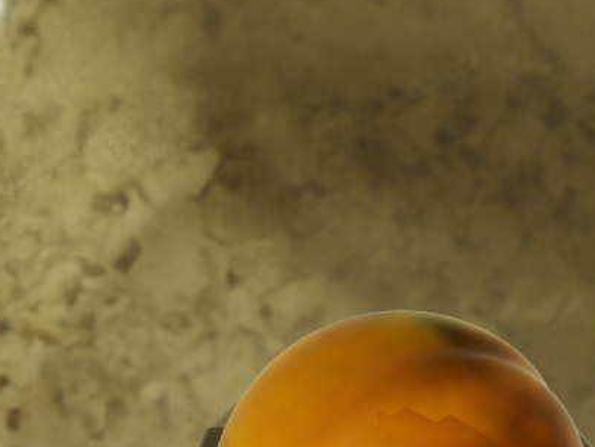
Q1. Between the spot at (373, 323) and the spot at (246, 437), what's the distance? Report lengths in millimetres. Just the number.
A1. 26

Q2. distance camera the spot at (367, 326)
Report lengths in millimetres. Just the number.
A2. 150

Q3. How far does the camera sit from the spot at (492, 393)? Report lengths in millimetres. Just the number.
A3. 137

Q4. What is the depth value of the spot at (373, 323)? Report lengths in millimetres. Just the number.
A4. 151

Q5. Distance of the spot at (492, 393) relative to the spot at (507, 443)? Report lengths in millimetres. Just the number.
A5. 8

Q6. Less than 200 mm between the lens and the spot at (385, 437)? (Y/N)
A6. Y

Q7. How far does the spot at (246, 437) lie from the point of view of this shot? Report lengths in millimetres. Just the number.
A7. 144

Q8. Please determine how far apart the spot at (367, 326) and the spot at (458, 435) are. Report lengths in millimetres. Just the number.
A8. 26

